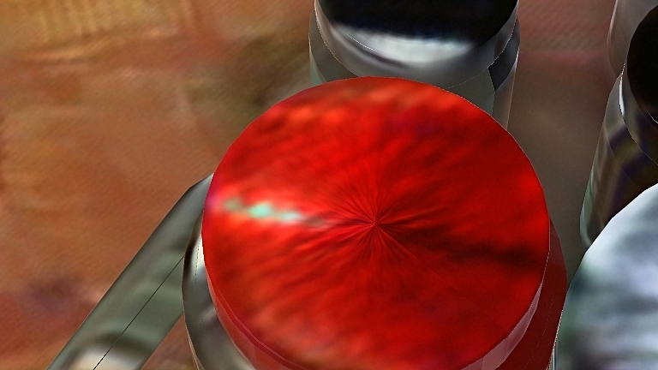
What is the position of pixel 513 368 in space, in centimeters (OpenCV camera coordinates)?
(4.3, 4.3, 42.5)

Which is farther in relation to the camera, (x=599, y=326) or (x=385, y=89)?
(x=385, y=89)

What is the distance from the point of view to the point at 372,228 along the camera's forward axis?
16.40 inches

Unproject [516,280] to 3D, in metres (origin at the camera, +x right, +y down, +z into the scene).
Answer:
(0.042, 0.021, 0.410)

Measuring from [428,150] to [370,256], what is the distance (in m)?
0.031

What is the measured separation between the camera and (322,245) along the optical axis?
0.415m

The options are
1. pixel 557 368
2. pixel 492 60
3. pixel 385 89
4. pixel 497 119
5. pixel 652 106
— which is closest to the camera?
pixel 557 368

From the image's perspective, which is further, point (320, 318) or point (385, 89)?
point (385, 89)

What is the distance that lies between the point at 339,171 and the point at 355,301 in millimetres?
33

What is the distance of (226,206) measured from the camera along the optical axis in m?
0.420

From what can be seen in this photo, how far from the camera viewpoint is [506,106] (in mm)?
550

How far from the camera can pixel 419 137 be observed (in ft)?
1.402

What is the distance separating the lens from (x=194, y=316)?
1.432 ft

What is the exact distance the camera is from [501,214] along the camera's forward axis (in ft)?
1.371

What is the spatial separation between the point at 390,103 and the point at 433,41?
2.78 inches

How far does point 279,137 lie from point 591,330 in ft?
0.312

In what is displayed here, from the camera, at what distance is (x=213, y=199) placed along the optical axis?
0.421 metres
